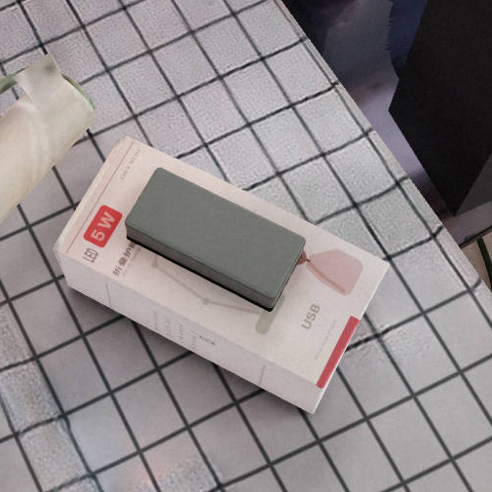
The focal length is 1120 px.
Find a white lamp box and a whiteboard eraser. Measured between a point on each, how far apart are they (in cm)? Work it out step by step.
White lamp box: at (285, 346), depth: about 73.0 cm
Whiteboard eraser: at (185, 219), depth: about 73.8 cm
Gap across the image: about 10.4 cm
Depth gap = 73.8 - 73.0 = 0.8 cm
Straight-line distance = sqrt(gap across the image^2 + depth gap^2) = sqrt(10.4^2 + 0.8^2) = 10.4 cm
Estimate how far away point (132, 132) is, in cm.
88.7
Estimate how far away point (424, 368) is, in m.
0.79
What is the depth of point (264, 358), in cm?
72.8
